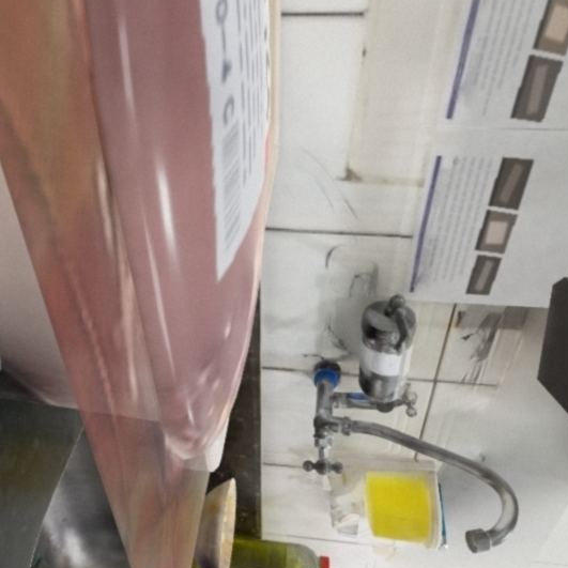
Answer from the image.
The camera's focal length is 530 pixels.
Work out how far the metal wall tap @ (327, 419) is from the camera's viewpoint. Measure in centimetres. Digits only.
71.6
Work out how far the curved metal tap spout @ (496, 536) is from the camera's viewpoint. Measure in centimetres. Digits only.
57.9
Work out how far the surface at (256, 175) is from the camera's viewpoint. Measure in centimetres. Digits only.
16.6
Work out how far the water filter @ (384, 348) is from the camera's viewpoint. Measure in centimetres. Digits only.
65.9
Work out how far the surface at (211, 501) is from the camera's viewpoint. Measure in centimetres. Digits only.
83.1
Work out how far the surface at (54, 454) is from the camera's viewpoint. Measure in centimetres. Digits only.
34.5
